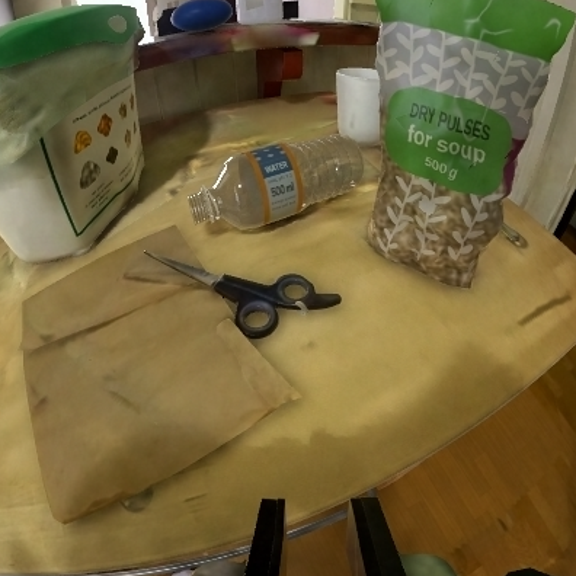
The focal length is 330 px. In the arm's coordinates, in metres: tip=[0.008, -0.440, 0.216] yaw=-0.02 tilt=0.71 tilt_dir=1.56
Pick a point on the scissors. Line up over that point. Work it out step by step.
Scissors: pixel (265, 298)
Where the gripper would land: (311, 530)
Offset right in the picture ≈ -0.032 m
Offset up in the picture ≈ 0.144 m
Picture right, in the arm's axes = (cos(yaw), sin(yaw)) = (cos(-0.02), sin(-0.02)) = (1.000, -0.020)
Picture up, in the arm's axes = (-sin(yaw), cos(yaw)) = (0.020, 1.000)
Move = offset right × picture right + offset up × picture up = -0.032 × (1.000, -0.020) + 0.144 × (0.020, 1.000) = (-0.029, 0.145) m
New position = tip + move = (0.008, -0.440) + (-0.029, 0.145) = (-0.021, -0.295) m
Distance to move = √((-0.029)² + 0.145²) = 0.148 m
Lined up before the move (within 0.02 m)? 0.148 ≥ 0.02, so no
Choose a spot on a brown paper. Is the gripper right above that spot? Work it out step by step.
Brown paper: pixel (127, 399)
Where the gripper would land: (311, 530)
Offset right in the picture ≈ -0.114 m
Offset up in the picture ≈ 0.065 m
Picture right, in the arm's axes = (cos(yaw), sin(yaw)) = (cos(-0.02), sin(-0.02)) = (1.000, -0.020)
Picture up, in the arm's axes = (-sin(yaw), cos(yaw)) = (0.020, 1.000)
Move = offset right × picture right + offset up × picture up = -0.114 × (1.000, -0.020) + 0.065 × (0.020, 1.000) = (-0.113, 0.067) m
New position = tip + move = (0.008, -0.440) + (-0.113, 0.067) = (-0.105, -0.373) m
Distance to move = √((-0.113)² + 0.067²) = 0.131 m
Lined up (within 0.02 m)? 0.131 ≥ 0.02, so no
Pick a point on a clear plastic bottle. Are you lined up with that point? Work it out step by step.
Clear plastic bottle: pixel (285, 191)
Where the gripper would land: (311, 530)
Offset right in the picture ≈ -0.021 m
Offset up in the picture ≈ 0.228 m
Picture right, in the arm's axes = (cos(yaw), sin(yaw)) = (cos(-0.02), sin(-0.02)) = (1.000, -0.020)
Picture up, in the arm's axes = (-sin(yaw), cos(yaw)) = (0.020, 1.000)
Move = offset right × picture right + offset up × picture up = -0.021 × (1.000, -0.020) + 0.228 × (0.020, 1.000) = (-0.016, 0.228) m
New position = tip + move = (0.008, -0.440) + (-0.016, 0.228) = (-0.008, -0.212) m
Distance to move = √((-0.016)² + 0.228²) = 0.229 m
Lined up (within 0.02 m)? 0.229 ≥ 0.02, so no
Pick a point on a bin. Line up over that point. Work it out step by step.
Bin: pixel (61, 124)
Where the gripper would land: (311, 530)
Offset right in the picture ≈ -0.197 m
Offset up in the picture ≈ 0.221 m
Picture right, in the arm's axes = (cos(yaw), sin(yaw)) = (cos(-0.02), sin(-0.02)) = (1.000, -0.020)
Picture up, in the arm's axes = (-sin(yaw), cos(yaw)) = (0.020, 1.000)
Move = offset right × picture right + offset up × picture up = -0.197 × (1.000, -0.020) + 0.221 × (0.020, 1.000) = (-0.193, 0.225) m
New position = tip + move = (0.008, -0.440) + (-0.193, 0.225) = (-0.185, -0.215) m
Distance to move = √((-0.193)² + 0.225²) = 0.296 m
Lined up before the move (within 0.02 m)? 0.296 ≥ 0.02, so no
